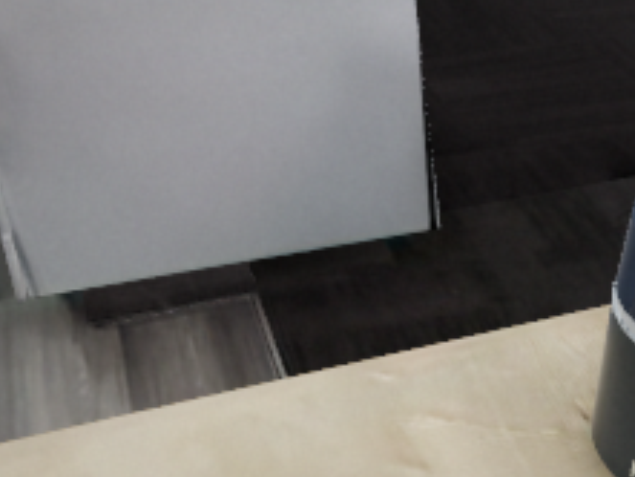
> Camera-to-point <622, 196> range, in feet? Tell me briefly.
7.3 ft.
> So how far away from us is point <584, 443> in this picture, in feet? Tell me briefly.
1.6 ft or so.
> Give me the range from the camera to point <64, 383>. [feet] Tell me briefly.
5.9 ft or so.
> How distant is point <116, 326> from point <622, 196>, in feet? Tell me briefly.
approx 3.9 ft
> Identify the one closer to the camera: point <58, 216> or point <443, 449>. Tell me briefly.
It's point <443, 449>.
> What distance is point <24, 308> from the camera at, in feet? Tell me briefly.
I'd estimate 6.5 ft.
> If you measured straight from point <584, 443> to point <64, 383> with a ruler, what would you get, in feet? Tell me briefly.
Roughly 4.7 ft.
